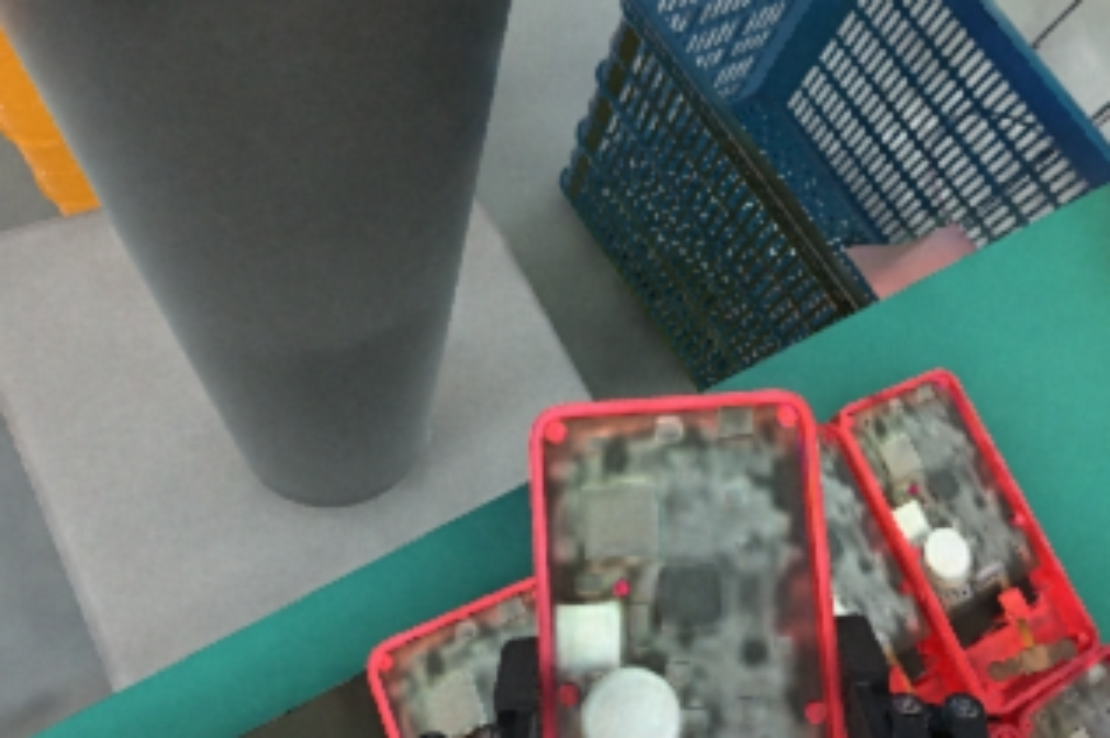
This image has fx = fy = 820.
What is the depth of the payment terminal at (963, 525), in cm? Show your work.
Physical size ~ 12.4 cm
Edges: (891, 388), (1047, 684)
Size in pixels = sqrt((1047 - 891)**2 + (684 - 388)**2) = 335 px
Distance = focal length * physical size / size in pixels = 820 * 12.4 / 335 = 30.4 cm
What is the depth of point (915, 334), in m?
0.39
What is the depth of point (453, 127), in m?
0.30
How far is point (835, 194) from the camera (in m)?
1.39
